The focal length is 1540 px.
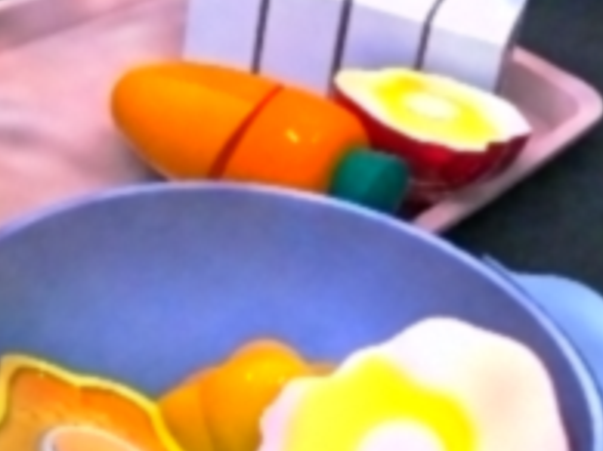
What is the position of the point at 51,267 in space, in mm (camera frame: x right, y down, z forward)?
(-48, 8, 298)

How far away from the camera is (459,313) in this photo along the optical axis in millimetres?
305

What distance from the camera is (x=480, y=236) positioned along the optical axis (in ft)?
1.35

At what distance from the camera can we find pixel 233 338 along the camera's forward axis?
0.32 metres

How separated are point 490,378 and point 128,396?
0.07 m

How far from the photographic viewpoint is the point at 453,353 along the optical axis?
27.0cm

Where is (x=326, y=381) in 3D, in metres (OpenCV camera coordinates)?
(0.004, 0.028, 0.272)

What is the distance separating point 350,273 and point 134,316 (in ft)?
0.15

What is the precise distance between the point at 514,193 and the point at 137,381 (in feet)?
0.51

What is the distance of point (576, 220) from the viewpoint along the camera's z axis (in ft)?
1.40

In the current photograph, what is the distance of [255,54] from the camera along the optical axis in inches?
17.69

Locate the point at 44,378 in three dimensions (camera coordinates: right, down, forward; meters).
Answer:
(-0.048, 0.029, 0.288)

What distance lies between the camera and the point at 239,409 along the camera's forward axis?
0.29m

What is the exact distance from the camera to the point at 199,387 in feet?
0.96

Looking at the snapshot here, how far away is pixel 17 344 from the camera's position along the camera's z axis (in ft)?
0.97
